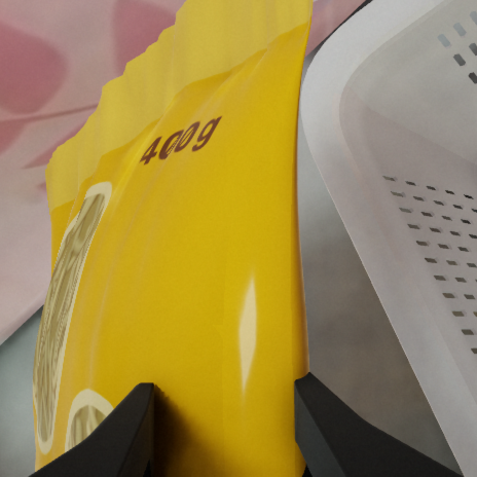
the white plastic basket @ (402, 87) left-right relation to gripper - Right.
the white plastic basket @ (402, 87) camera range - 354 mm.
